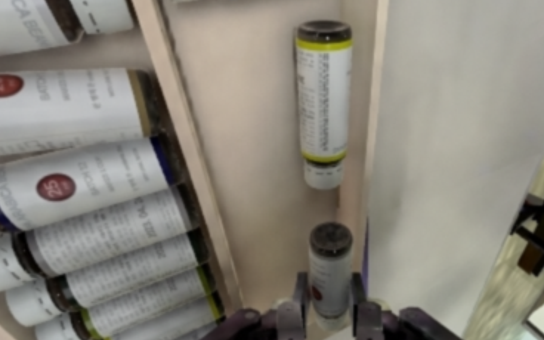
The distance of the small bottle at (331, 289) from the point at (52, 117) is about 0.142 m.
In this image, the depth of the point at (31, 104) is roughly 0.117 m.
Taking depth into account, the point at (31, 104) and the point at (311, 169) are 0.112 m apart.
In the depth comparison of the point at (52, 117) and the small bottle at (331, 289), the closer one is the point at (52, 117).
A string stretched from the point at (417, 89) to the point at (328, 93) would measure 0.089 m.
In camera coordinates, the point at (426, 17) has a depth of 0.186 m.
